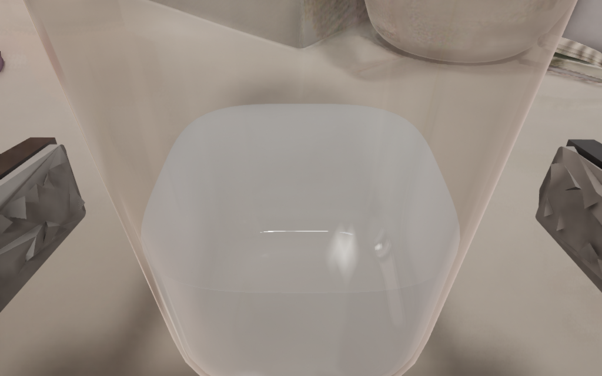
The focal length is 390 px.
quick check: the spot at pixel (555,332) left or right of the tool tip right
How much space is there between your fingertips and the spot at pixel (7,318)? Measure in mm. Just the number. 136
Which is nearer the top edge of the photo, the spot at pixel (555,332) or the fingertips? the fingertips
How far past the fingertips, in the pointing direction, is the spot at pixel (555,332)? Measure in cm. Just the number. 3.2
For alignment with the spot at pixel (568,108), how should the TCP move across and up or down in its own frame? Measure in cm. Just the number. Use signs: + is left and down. -17.0, 4.7
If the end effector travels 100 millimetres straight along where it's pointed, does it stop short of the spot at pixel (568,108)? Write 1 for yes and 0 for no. 1
